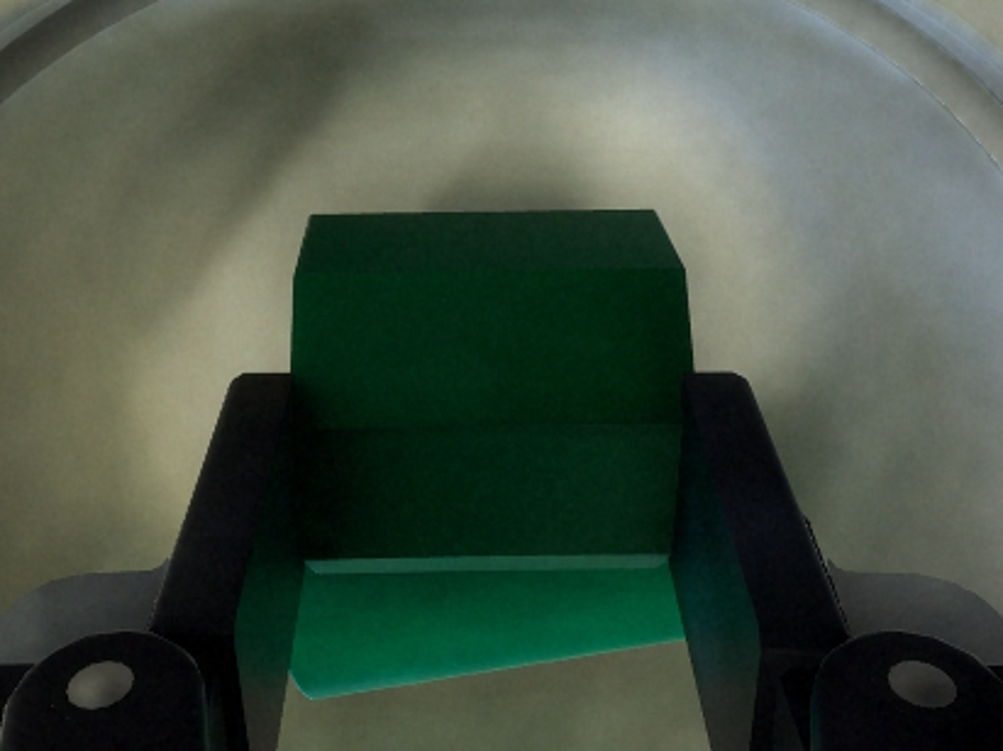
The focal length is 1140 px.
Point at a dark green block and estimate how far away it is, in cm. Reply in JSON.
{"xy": [516, 337], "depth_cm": 11.0}
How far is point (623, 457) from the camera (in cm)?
10.9
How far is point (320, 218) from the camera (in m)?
0.125
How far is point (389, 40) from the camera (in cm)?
14.0
